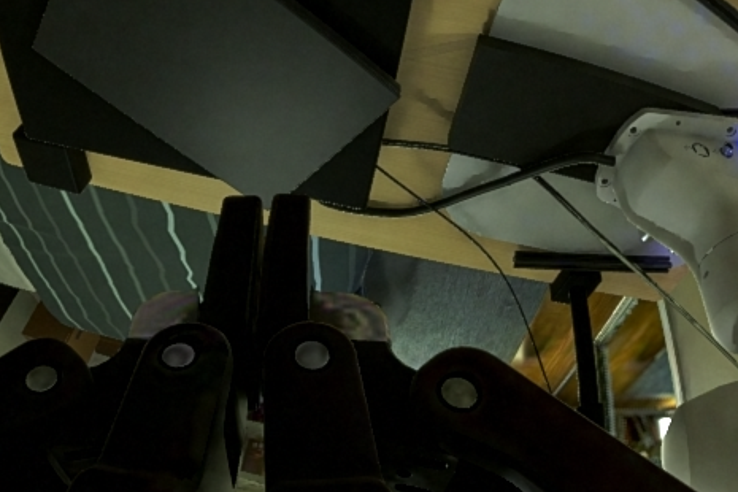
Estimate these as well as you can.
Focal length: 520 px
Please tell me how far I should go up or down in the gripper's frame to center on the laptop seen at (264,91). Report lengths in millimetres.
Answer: down: 104 mm
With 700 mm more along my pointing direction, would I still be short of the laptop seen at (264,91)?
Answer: no
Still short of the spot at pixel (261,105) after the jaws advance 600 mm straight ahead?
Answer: no
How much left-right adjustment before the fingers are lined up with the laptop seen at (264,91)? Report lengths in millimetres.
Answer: left: 27 mm
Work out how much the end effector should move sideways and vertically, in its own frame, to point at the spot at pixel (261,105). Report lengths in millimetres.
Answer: left: 31 mm, then down: 121 mm
